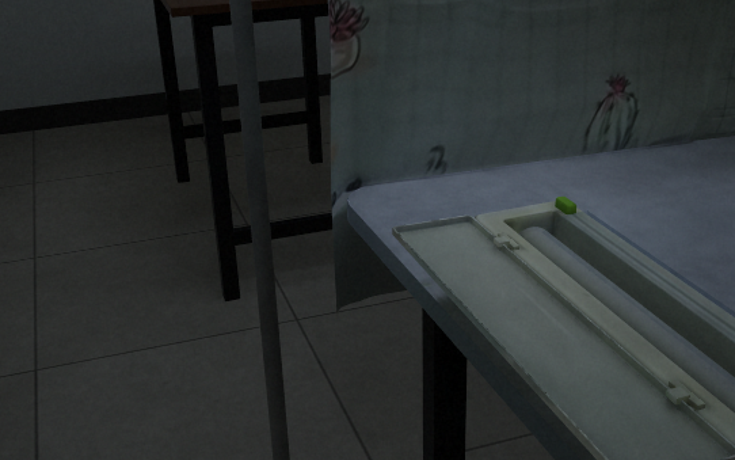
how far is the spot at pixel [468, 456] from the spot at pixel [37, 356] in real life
1.03 metres
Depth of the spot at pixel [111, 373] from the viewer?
2.02 metres
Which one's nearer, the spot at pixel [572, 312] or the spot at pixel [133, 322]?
The spot at pixel [572, 312]
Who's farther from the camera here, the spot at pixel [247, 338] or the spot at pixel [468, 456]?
The spot at pixel [247, 338]
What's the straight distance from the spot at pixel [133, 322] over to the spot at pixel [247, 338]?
0.30 metres
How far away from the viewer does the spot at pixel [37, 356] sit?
2.10 metres
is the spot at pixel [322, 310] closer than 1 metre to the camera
No
